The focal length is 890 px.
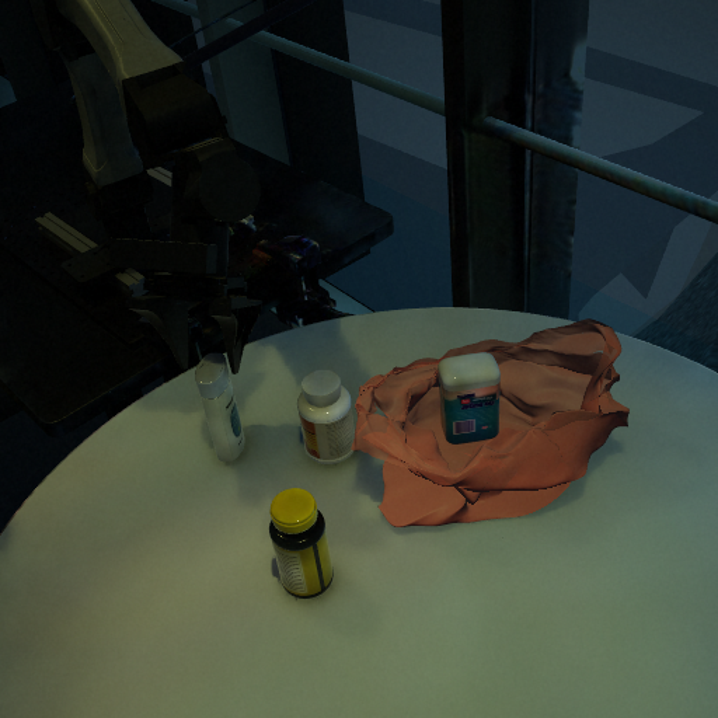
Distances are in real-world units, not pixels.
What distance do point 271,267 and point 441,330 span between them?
0.31 m

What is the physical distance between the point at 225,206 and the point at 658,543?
0.51 metres

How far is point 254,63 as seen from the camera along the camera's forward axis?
257.4 cm

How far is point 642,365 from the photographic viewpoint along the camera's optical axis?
1022 millimetres

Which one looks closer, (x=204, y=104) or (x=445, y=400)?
(x=204, y=104)

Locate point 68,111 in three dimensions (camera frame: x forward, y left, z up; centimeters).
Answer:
(178.1, 58.5, 49.8)

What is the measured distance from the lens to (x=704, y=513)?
0.86 metres

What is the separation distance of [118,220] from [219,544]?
0.55m

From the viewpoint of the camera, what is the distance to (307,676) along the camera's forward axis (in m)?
0.76

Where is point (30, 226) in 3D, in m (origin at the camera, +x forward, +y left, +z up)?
(1.425, 0.529, 0.213)

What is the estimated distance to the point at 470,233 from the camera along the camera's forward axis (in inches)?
77.93

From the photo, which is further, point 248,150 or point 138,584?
point 248,150

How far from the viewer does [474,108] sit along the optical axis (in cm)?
180.2

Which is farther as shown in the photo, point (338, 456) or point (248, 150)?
point (248, 150)

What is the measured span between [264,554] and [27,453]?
1.90m

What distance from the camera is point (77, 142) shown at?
167.0 centimetres

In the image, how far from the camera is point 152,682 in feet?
2.53
